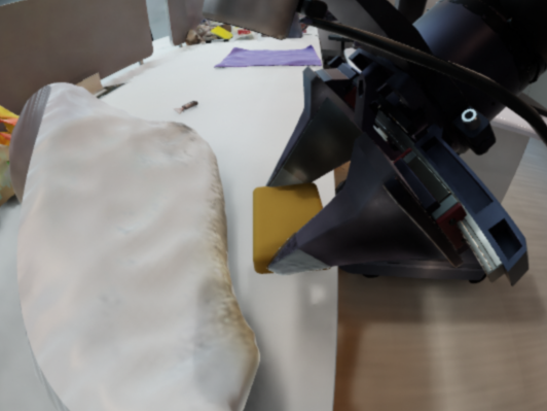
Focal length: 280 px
### From the camera's viewpoint, is the white curved slab at (90, 298) closer in than the purple cloth at (236, 53)?
1: No
2: Yes
2

### How far apart are the white curved slab at (90, 298) and the purple cloth at (236, 53) in real space, point to point?
1: 65.2 centimetres
2: 99.5 centimetres
2

### What is the direct line distance between pixel (223, 92) and pixel (241, 81)?
1: 11.7 centimetres
2: 8.0 centimetres
2

### From this vantage point, how far off is pixel (380, 296)?
1: 49.0 centimetres
2: 99.4 centimetres
3: 24.1 centimetres
2

### Camera-to-pixel (17, 340) range?
1: 9.1 centimetres
2: 29.7 centimetres
3: 13.5 centimetres
4: 20.0 centimetres
3

### Looking at this photo, is pixel (247, 196) or pixel (223, 92) farther from where the picture was taken?
1: pixel (247, 196)
2: pixel (223, 92)
2

### Quick one: depth of pixel (228, 147)?
1: 33.7 centimetres
2: 73.1 centimetres
1

